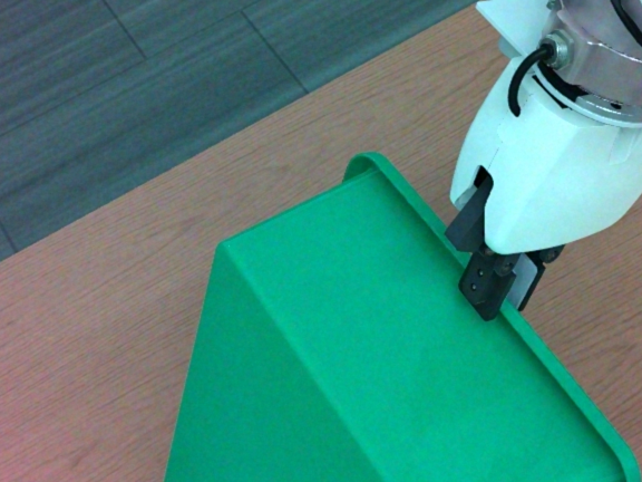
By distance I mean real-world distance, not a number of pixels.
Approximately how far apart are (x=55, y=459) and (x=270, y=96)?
128.7cm

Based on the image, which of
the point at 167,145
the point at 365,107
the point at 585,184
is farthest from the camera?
the point at 167,145

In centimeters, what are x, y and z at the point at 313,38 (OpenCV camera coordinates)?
(-1.4, -38.7, 241.4)

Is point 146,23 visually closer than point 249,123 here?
No

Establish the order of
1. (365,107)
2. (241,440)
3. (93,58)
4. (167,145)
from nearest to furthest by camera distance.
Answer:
(241,440)
(365,107)
(167,145)
(93,58)

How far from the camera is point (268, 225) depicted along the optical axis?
2.590ft

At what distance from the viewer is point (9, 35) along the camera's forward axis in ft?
8.301

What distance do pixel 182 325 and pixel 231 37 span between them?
4.313 feet

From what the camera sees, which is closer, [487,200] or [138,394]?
[487,200]

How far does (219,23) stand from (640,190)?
6.068 feet

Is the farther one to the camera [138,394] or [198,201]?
[198,201]

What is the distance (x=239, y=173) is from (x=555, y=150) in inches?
28.24

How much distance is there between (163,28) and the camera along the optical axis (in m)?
2.483

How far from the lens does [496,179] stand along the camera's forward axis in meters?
0.653

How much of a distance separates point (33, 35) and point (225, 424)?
1.841 metres

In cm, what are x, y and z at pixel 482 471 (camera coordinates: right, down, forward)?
(8.7, 12.5, 68.2)

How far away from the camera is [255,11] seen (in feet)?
8.118

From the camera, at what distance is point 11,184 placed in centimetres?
231.4

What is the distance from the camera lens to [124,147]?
232.6 cm

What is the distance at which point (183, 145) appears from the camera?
2.310m

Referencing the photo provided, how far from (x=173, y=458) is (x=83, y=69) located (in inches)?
64.62

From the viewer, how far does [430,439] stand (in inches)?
27.29

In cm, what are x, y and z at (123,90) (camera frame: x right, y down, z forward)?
(-37.6, -28.5, 240.5)
